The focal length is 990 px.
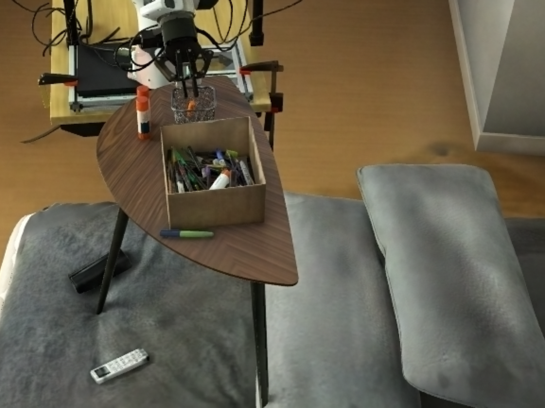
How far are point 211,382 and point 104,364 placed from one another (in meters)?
0.269

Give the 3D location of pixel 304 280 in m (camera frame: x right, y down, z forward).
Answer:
(0.076, 0.184, 2.379)

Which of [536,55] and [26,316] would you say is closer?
[26,316]

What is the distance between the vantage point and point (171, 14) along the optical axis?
2.178 metres

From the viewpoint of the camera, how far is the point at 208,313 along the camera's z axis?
252.3 cm

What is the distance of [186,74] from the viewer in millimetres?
2751

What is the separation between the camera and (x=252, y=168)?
7.207ft

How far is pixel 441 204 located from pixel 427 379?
0.491 metres

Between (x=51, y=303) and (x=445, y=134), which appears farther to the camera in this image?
(x=445, y=134)

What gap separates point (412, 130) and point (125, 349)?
1.905 m

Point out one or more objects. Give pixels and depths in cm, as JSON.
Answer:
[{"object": "grey cushion", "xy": [436, 257], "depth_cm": 233.3}, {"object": "blue-green marker", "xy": [180, 234], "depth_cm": 202.8}, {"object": "mesh container", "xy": [211, 110], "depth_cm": 219.0}, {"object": "white remote", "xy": [128, 362], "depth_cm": 238.5}, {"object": "brown cardboard box", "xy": [179, 204], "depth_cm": 199.9}]

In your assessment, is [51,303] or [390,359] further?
[51,303]

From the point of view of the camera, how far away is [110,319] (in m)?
2.516

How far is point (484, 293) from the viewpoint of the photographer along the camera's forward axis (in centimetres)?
228.0

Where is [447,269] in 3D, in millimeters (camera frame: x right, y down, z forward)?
(404, 152, 2309)

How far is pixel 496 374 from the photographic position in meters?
2.162

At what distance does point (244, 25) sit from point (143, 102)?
933mm

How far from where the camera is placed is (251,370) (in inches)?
94.11
